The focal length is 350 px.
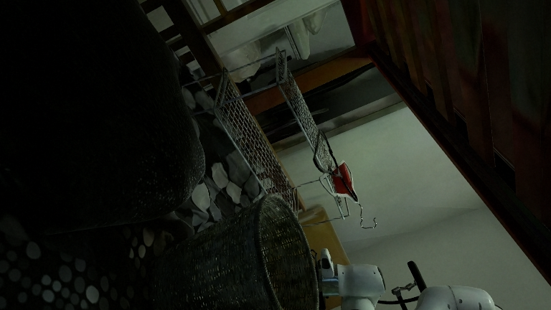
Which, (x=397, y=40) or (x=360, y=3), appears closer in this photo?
(x=397, y=40)

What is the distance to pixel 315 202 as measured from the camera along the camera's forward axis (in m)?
2.762

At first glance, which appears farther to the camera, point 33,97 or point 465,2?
point 465,2

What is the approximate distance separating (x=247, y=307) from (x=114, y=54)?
0.475 meters

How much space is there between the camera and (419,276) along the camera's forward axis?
156.6cm

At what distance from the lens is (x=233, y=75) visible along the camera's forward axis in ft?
7.637

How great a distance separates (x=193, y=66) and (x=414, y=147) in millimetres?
1608

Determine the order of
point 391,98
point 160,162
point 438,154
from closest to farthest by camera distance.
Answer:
point 160,162 → point 391,98 → point 438,154

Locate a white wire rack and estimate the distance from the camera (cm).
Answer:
(222, 96), 96.5 cm

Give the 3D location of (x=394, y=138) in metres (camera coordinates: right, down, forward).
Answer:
(0.826, -0.117, 2.455)

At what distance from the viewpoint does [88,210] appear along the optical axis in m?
0.523

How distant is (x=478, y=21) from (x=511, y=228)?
33.2 centimetres

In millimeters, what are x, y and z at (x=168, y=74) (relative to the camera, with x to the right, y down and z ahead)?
(-225, -169, 738)

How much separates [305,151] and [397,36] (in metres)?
1.523

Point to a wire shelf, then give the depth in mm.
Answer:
(279, 52), 1050 mm

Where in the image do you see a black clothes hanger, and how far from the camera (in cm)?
[338, 174], 110.5 cm

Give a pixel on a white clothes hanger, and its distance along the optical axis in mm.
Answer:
(320, 179), 960 mm

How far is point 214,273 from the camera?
2.052 ft

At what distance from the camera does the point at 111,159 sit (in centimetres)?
54.1

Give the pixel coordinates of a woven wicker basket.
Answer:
(222,234)

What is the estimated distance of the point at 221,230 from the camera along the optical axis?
67.8 centimetres

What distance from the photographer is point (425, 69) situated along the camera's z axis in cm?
85.7
